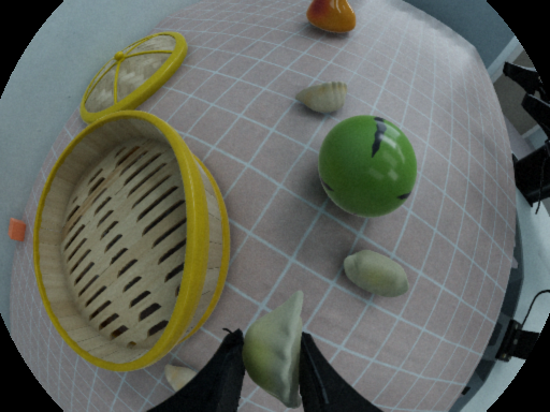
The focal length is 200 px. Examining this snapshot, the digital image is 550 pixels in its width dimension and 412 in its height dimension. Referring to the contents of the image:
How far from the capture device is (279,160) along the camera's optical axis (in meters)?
0.181

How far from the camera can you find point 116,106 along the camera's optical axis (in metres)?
0.189

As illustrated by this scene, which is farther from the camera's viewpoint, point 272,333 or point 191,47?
point 191,47

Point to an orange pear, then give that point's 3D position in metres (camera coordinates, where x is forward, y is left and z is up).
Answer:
(337, 16), at (0.197, -0.093, 0.281)

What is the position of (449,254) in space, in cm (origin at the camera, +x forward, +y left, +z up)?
(15.4, -18.4, -5.2)

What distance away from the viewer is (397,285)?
0.412 ft

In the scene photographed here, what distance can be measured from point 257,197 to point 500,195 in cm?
35.3

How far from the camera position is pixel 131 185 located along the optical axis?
15.2 cm

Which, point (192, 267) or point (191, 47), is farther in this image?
point (191, 47)

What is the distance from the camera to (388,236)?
0.162 metres

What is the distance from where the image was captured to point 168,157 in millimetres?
157

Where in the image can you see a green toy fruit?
[357, 161]

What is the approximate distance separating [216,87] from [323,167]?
17.3 centimetres

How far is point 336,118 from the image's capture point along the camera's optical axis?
7.50 inches

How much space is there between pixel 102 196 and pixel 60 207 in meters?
0.077

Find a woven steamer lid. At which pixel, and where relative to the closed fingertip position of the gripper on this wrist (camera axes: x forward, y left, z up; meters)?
(136, 83), offset (0.118, 0.186, 0.232)

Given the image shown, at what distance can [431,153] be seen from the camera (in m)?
0.182

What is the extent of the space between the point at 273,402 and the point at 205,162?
0.787ft

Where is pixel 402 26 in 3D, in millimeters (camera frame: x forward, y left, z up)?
(268, -293, 414)

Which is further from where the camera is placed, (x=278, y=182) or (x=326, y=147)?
(x=278, y=182)

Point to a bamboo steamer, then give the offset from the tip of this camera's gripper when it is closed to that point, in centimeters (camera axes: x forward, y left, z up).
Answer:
[208,281], offset (4.5, 4.2, 1.5)

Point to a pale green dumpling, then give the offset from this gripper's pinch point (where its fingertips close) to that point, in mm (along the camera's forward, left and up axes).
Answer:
(261, 364), offset (-18, 4, 6)

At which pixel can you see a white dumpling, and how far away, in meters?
[335, 93], 0.172 meters
